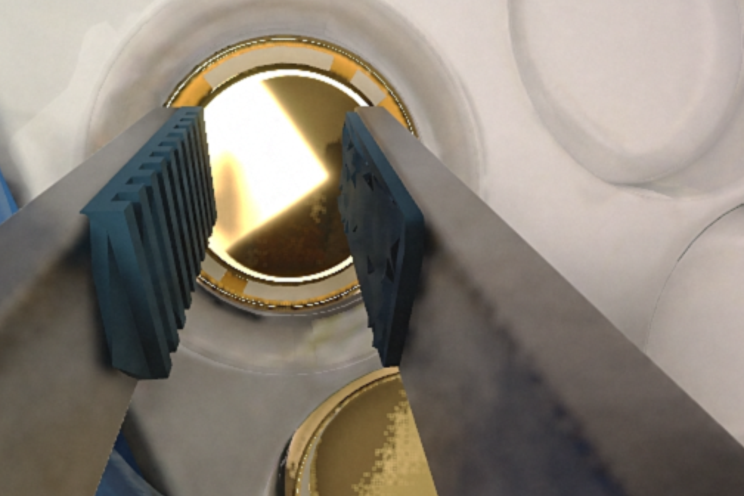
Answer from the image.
The remaining forward travel before the fingers are even with the point at [332, 154] is 1.9 centimeters.
The end effector points straight at the point at [306, 259] after shifting 0.6 centimeters to the right and 2.9 centimeters down.
Depth-wise, along the approach, the point at [235, 132] lies in front of the fingers by 2.2 centimeters.
The approach depth from the fingertips to the point at [306, 259] is about 0.7 centimeters.
To bring the tool in line with the point at [235, 132], nudge it left.
